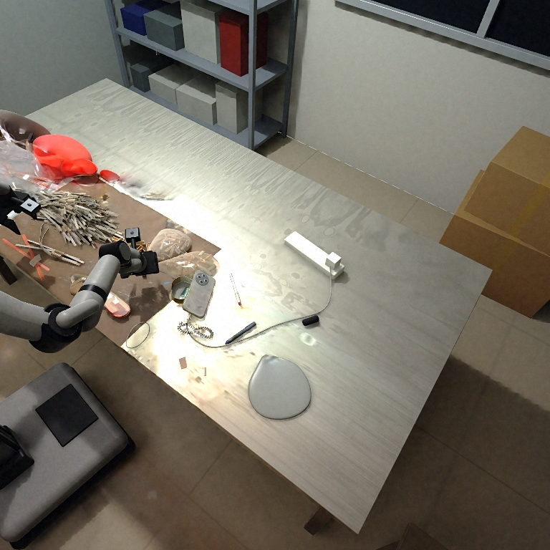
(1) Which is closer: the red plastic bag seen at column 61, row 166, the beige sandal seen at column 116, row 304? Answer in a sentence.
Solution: Of the red plastic bag seen at column 61, row 166 and the beige sandal seen at column 116, row 304, the camera is closer to the beige sandal.
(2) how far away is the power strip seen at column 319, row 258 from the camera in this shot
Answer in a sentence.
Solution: Along the camera's viewing axis, the power strip seen at column 319, row 258 is 1.44 metres out.
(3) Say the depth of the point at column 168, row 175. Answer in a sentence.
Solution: In camera coordinates, the point at column 168, row 175 has a depth of 1.71 metres.
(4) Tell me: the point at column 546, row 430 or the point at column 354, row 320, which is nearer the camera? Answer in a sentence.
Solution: Between the point at column 546, row 430 and the point at column 354, row 320, the lens is nearest to the point at column 354, row 320.
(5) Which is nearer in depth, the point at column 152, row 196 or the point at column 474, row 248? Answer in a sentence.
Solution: Between the point at column 152, row 196 and the point at column 474, row 248, the lens is nearest to the point at column 152, row 196.
